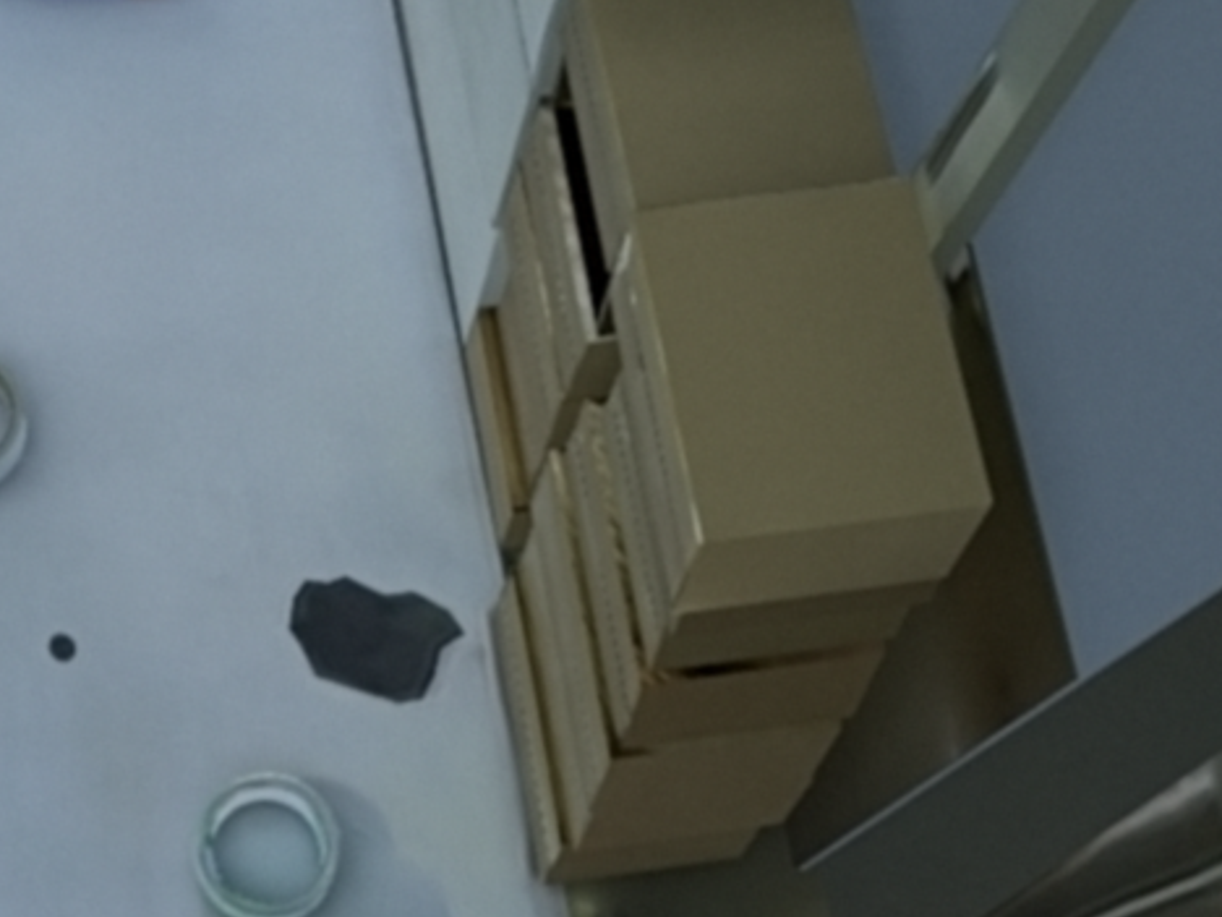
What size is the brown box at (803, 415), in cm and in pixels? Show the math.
True span ≈ 18.9 cm
Edge pixels: (761, 196), (838, 591)
Apparent span = √((838 - 761)² + (591 - 196)²) = 402 px
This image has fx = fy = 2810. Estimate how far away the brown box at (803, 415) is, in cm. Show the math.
Depth = focal length × true span / apparent span = 2810 × 18.9 / 402 = 132.1 cm
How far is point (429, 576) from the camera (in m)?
1.935
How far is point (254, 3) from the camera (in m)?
2.076
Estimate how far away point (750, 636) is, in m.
1.477
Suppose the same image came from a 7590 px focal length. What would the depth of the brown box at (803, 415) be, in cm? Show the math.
Depth = focal length × true span / apparent span = 7590 × 18.9 / 402 = 356.8 cm
